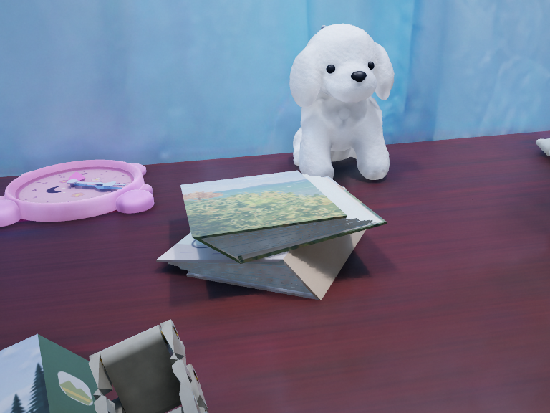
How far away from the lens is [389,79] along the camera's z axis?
729 mm

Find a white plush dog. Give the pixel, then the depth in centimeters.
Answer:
(341,102), 75.0 centimeters

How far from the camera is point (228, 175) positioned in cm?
81.1

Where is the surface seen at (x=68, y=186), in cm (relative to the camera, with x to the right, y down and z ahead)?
(-26.7, -2.6, 76.4)

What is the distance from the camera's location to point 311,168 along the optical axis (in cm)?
75.2

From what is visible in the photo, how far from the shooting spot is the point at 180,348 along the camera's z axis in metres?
0.210

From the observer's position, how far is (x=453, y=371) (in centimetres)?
40.7

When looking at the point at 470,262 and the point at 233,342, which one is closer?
the point at 233,342

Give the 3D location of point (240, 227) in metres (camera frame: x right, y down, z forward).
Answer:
(-0.030, 0.018, 0.505)

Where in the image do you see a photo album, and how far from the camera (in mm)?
(319, 209), 536 mm

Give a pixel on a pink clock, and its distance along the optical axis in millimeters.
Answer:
(92, 181), 776 millimeters

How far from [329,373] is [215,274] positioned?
0.169 meters

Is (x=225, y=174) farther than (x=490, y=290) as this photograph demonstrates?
Yes

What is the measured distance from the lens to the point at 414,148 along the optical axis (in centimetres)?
89.3

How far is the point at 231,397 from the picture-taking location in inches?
15.52

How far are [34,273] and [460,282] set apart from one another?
1.318ft

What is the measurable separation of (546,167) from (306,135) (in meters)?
0.335

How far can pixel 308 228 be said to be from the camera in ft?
1.690

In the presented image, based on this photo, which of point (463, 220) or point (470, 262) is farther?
point (463, 220)

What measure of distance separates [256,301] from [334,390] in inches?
5.13
